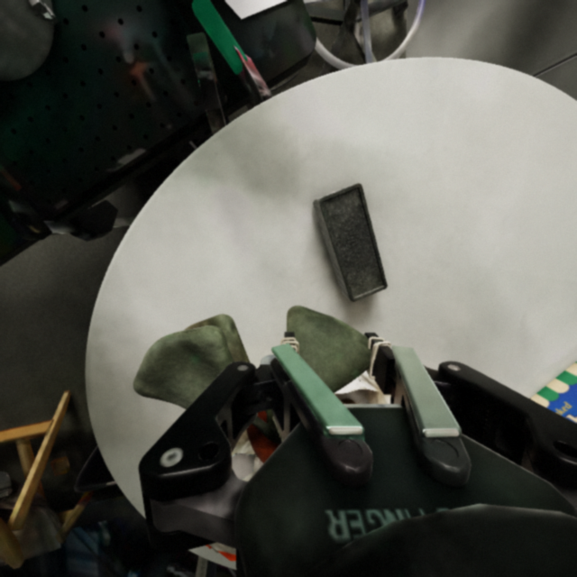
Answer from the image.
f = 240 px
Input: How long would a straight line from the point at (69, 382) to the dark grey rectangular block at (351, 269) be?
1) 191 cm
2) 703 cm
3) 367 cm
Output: 1
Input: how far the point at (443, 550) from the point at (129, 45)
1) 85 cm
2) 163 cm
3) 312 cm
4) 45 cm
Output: 4
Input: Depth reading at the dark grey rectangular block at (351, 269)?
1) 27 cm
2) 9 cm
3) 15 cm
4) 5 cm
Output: 1
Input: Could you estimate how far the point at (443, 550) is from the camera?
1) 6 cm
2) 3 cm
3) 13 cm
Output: 2
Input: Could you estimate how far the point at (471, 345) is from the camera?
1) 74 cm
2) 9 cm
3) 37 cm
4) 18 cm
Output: 3
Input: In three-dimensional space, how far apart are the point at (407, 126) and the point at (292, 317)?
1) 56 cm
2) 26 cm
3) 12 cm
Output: 2
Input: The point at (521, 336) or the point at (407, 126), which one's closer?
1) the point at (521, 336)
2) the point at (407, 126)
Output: 2
